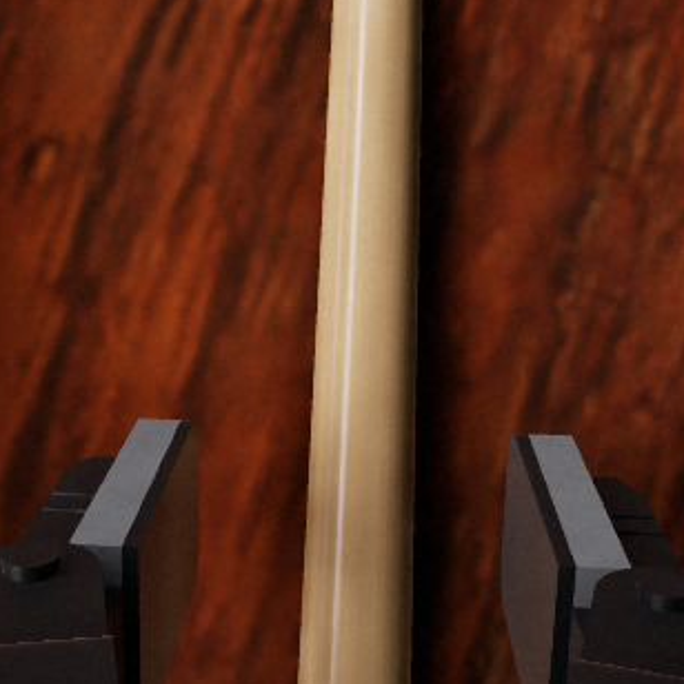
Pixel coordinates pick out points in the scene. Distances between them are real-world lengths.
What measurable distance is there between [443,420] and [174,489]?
0.153 ft

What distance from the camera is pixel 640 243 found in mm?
173

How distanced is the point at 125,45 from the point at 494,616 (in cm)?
9.1

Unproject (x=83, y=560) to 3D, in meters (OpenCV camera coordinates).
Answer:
(-0.023, 0.019, 0.114)

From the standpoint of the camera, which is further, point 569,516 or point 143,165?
point 143,165

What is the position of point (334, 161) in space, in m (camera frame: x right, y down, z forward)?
(-0.001, -0.023, 0.165)

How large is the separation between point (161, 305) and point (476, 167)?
46 mm

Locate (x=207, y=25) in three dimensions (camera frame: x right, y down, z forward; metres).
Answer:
(-0.018, -0.043, 0.174)

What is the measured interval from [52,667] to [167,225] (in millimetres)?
94

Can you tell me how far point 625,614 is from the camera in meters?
0.108

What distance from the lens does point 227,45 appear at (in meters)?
0.174

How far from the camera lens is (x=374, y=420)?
0.161 m

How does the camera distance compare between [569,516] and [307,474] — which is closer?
[569,516]

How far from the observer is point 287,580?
0.565ft

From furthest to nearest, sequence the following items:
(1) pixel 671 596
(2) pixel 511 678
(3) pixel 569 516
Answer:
(2) pixel 511 678
(3) pixel 569 516
(1) pixel 671 596

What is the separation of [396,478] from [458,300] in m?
0.027

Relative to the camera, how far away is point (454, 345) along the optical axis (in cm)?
17.3

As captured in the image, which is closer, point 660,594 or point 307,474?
point 660,594

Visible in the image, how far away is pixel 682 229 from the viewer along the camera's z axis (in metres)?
0.173

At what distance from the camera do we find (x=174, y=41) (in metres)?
0.174

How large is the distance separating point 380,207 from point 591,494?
0.048 m

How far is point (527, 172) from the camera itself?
173mm

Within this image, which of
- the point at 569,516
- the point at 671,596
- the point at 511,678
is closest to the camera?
the point at 671,596
